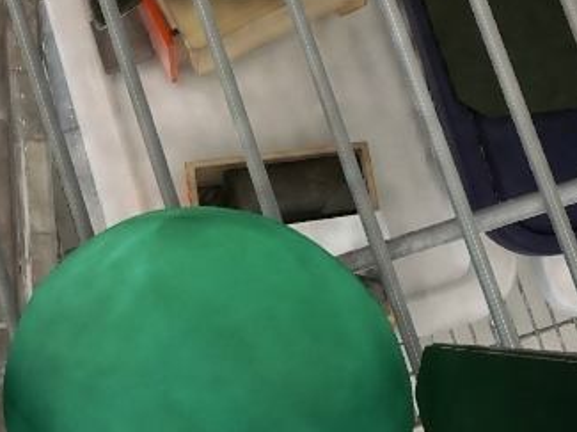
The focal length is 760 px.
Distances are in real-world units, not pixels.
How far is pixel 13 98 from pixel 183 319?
65.6 centimetres

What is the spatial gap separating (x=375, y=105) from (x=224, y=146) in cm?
12.5

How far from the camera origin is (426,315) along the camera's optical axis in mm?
583

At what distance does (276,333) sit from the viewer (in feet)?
0.349

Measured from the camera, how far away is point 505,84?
0.581 ft

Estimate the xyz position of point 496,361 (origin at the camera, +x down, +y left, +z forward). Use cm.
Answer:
(1.8, -2.5, 9.5)

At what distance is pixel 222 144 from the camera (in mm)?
598

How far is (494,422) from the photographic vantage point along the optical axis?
0.096 metres

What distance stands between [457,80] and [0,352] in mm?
449

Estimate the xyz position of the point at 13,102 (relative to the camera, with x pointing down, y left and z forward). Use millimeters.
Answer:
(-106, 259, 700)

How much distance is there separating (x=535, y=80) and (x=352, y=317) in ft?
1.537

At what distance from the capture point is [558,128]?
54.6cm

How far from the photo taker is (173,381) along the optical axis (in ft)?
0.332

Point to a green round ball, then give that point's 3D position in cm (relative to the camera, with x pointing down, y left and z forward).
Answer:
(155, 431), at (2.9, 1.8, 10.0)

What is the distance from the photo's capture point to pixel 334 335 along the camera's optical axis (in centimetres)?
11.1
